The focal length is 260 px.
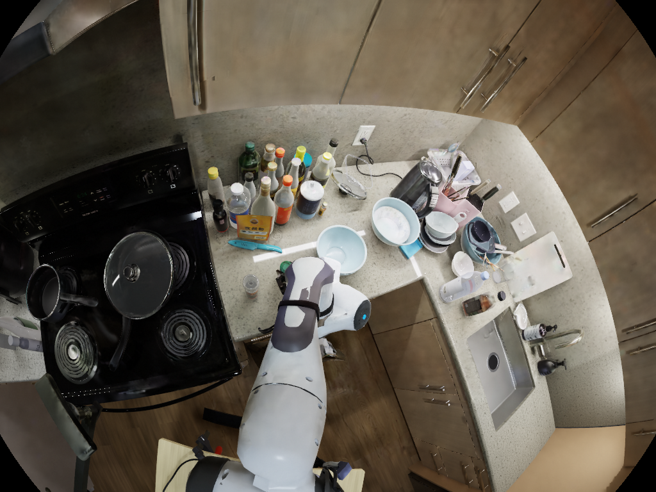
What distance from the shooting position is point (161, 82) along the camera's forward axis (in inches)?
18.56

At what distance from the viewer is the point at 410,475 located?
1303 mm

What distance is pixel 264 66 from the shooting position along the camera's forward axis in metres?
0.326

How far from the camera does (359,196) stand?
3.378 feet

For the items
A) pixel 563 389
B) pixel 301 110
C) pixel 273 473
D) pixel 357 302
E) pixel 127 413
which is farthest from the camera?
pixel 127 413

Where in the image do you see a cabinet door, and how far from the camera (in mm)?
(416, 369), 1258 mm

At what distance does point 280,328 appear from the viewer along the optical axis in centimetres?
35.7

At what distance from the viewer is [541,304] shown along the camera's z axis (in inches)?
41.33

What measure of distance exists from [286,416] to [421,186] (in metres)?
0.956

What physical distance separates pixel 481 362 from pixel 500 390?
0.813 feet

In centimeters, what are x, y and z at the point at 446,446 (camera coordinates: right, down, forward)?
(68.0, 115.5, 107.7)

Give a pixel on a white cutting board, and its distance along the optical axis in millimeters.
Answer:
(541,270), 1004 millimeters

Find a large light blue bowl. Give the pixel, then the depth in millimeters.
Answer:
(400, 204), 1067 millimeters

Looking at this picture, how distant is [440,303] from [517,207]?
2.256 ft

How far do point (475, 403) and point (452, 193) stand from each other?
37.96 inches

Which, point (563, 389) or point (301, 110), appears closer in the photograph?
point (301, 110)

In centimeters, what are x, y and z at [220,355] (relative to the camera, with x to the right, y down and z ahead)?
(-32.2, 32.8, 69.1)

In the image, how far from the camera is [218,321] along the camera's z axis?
0.720 metres

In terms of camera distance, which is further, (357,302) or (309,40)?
(357,302)

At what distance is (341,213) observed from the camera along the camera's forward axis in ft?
3.502
